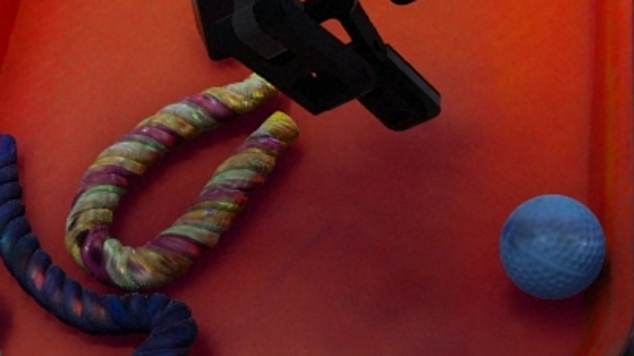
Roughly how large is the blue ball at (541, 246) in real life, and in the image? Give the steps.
Physical size ~ 4.0 cm
Edges: (499, 246), (605, 246)
Size in the image = 605 - 499 = 106 px
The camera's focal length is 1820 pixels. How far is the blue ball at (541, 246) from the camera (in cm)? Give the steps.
Distance = focal length * physical size / size in the image = 1820 * 4.0 / 106 = 68.7 cm
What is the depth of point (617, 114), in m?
0.754
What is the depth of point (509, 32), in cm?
81.1
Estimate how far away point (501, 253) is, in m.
0.701
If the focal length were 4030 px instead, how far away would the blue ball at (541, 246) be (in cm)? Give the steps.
Distance = focal length * physical size / size in the image = 4030 * 4.0 / 106 = 152.1 cm
